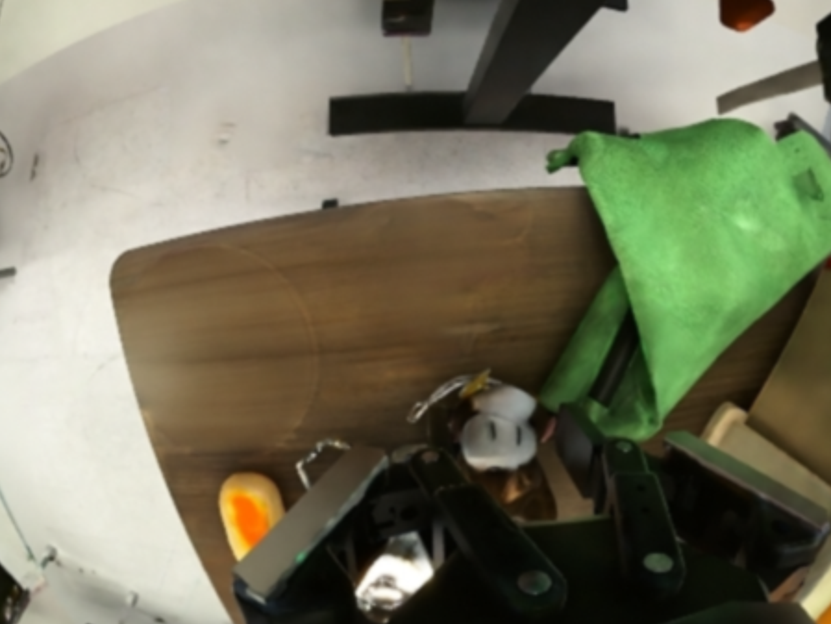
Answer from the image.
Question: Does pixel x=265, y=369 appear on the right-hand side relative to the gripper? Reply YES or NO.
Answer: NO

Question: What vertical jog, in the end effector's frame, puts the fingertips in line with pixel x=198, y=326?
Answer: 0.037 meters up

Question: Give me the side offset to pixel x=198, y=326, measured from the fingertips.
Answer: 0.132 meters left

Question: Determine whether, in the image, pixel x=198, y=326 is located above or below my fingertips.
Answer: above

